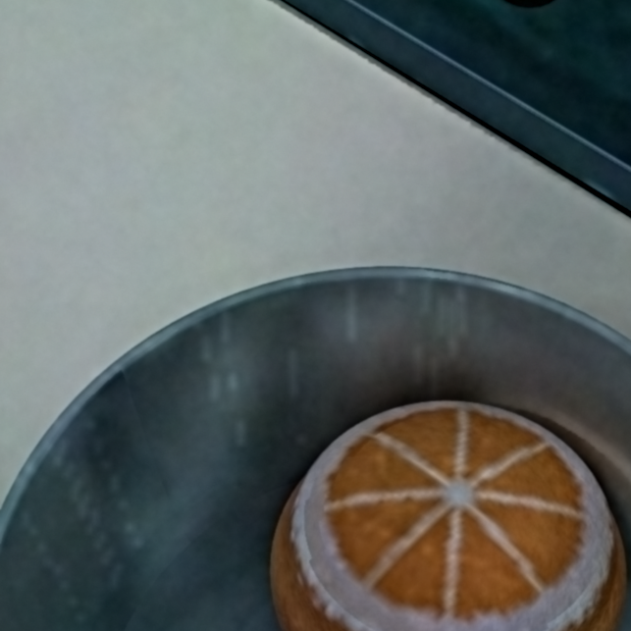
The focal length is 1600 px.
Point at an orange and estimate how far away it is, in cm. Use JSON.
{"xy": [414, 508], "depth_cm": 24.1}
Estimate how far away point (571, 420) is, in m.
0.265
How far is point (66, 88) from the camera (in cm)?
33.4
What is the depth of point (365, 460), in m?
0.249
